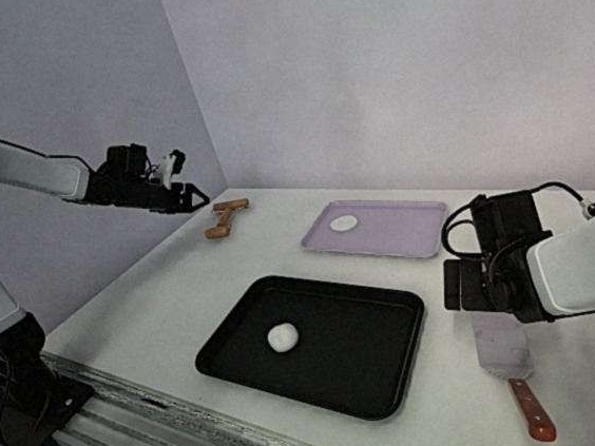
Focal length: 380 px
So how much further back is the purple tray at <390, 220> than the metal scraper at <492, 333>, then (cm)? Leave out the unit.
33.1
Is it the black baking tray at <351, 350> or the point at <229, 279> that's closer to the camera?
black baking tray at <351, 350>
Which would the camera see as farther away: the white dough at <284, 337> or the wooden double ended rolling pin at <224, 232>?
wooden double ended rolling pin
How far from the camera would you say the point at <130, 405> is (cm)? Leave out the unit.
61.6
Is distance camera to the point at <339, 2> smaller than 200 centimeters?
Yes.
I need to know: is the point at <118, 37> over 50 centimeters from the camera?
Yes.
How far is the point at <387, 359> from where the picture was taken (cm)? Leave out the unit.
57.2
